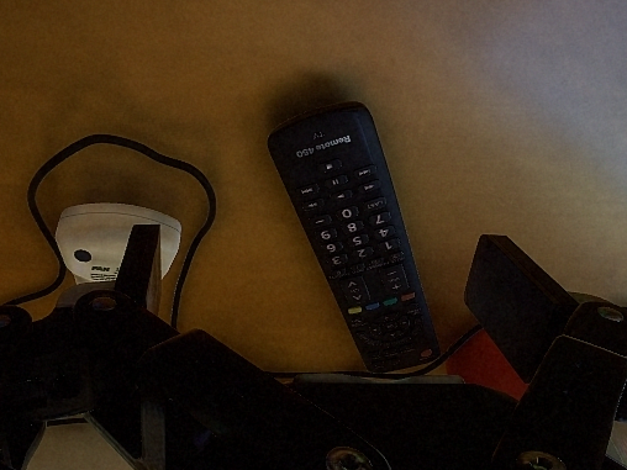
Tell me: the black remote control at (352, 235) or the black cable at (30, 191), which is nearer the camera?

black cable

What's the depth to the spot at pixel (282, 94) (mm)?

288

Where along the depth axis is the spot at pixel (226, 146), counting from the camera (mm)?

302

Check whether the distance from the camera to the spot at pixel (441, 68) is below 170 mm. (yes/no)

No

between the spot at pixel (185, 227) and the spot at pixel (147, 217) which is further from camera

spot at pixel (185, 227)

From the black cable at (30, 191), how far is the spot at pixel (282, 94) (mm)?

131

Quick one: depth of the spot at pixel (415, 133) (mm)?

314

